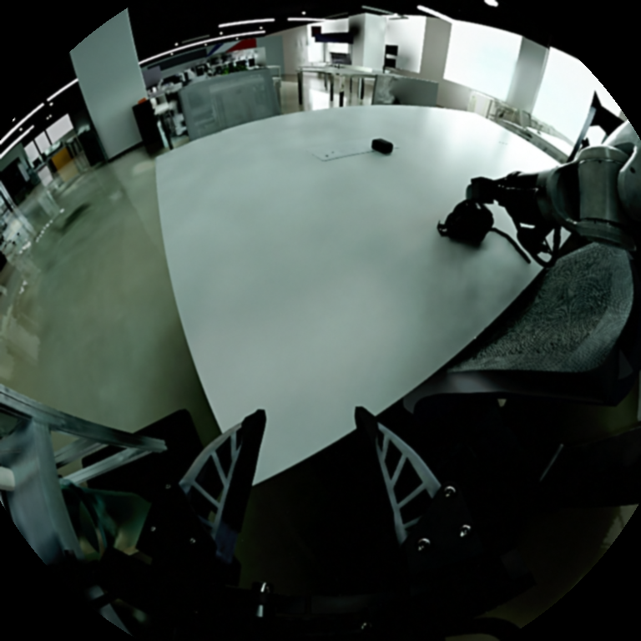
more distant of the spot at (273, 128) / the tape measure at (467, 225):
the spot at (273, 128)
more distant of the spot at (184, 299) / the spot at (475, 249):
the spot at (475, 249)
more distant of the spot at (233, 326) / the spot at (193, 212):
the spot at (193, 212)
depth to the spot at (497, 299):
0.365 m
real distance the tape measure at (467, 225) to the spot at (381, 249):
0.184 m
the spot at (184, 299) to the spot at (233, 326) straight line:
0.109 m
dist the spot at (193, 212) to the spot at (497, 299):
0.647 m
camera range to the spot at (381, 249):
0.417 m
